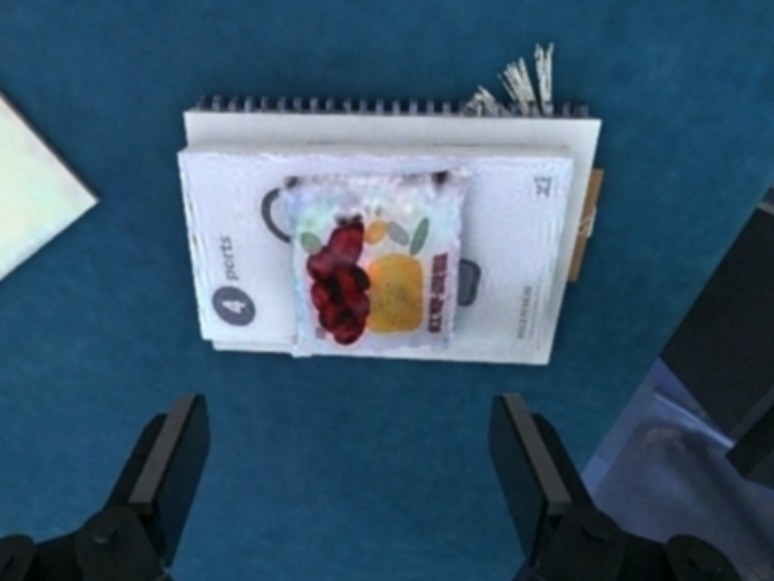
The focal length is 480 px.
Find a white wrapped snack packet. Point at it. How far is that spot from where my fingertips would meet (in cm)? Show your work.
Where the fingertips would meet: at (349, 402), depth ≈ 15.1 cm
White wrapped snack packet: at (368, 239), depth ≈ 22.5 cm
Forward = object depth - fingertip depth = 22.5 - 15.1 = 7.4 cm
Right of the fingertips ≈ 0.9 cm
Down from the fingertips ≈ -4.9 cm
Distance = √(forward² + right² + down²) = √(7.4² + 0.9² + (-4.9)²) = 8.9 cm
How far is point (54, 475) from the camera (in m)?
0.38
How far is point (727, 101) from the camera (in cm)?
24.6
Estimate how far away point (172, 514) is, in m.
0.12
